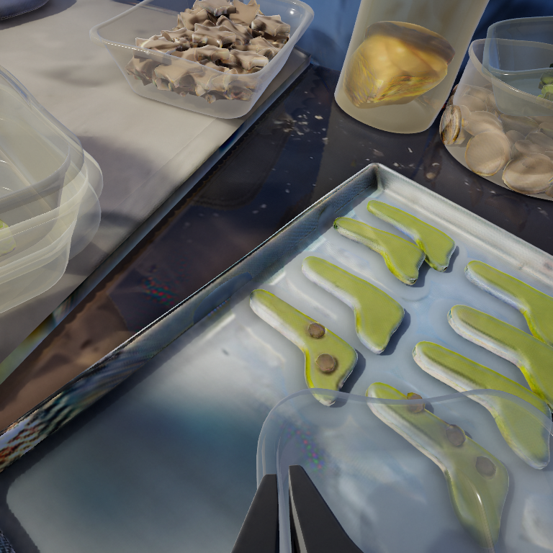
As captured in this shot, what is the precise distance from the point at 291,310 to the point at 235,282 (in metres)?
0.035

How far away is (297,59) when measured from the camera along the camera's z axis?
1.416 feet

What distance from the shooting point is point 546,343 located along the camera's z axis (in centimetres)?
23.4

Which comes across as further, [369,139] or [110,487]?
[369,139]

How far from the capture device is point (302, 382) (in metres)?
0.204

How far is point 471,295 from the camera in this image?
0.847ft

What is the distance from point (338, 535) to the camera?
0.069 metres

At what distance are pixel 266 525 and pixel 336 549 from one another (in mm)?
17

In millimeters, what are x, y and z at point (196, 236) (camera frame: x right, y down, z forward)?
(-49, -25, 263)

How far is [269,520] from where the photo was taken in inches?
3.13

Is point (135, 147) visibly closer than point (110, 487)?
No

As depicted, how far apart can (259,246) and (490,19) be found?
331 millimetres

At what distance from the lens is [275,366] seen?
208 millimetres

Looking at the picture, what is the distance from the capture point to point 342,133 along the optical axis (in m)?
0.370

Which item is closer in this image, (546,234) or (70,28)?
(546,234)

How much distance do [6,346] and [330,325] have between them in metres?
0.154

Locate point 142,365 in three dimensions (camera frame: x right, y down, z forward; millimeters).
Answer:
(-63, 42, 198)
